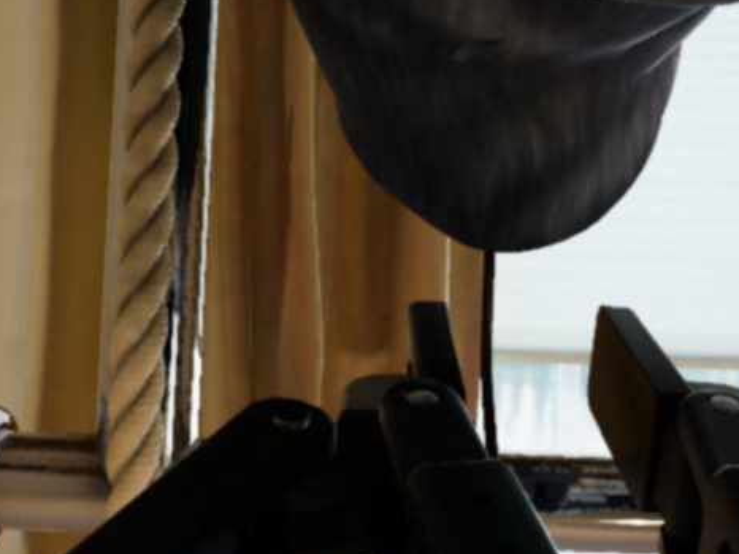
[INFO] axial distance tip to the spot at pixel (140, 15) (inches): 1.4
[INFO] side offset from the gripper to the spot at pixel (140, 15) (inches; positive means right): -3.1
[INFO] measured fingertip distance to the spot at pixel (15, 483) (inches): 4.6
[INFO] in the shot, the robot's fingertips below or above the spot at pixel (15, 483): above
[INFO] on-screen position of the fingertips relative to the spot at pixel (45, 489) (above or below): above
